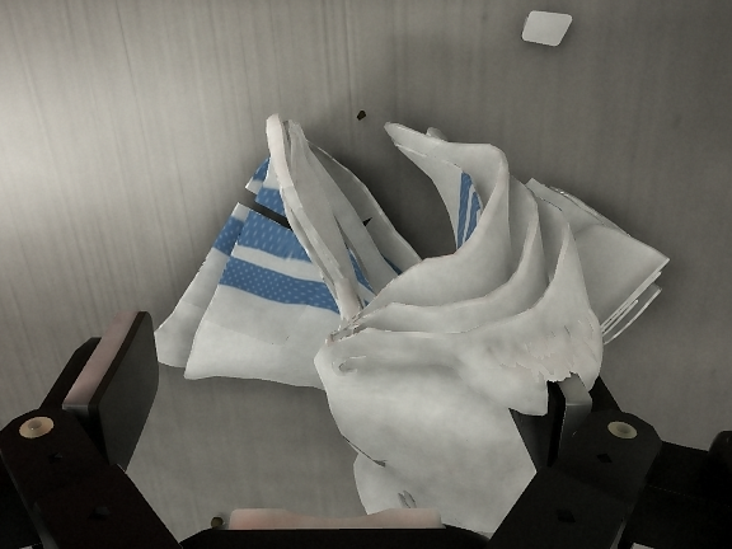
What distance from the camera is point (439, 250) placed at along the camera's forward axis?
9.41 inches

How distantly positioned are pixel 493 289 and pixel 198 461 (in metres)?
0.19

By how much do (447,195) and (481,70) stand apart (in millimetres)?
46

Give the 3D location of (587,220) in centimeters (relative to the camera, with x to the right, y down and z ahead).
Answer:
(7.6, -1.9, 22.9)

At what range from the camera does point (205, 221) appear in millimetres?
229

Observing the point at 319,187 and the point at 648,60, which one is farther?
the point at 648,60

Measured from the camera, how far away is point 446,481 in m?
0.18

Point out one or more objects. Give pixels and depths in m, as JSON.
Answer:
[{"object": "white towel", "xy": [380, 322], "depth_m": 0.130}]

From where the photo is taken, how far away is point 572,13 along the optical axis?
0.20 meters

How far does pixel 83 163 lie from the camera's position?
21.7 cm

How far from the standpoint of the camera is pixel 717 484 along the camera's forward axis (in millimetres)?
104

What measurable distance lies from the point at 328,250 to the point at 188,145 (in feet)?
0.28

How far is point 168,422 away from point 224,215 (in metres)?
0.10

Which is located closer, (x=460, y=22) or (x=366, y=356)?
(x=366, y=356)

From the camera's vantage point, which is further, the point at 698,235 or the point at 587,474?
the point at 698,235

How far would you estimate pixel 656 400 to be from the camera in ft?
0.90

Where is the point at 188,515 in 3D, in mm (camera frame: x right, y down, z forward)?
(-81, 110, 291)

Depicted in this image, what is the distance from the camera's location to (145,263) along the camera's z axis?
0.771ft
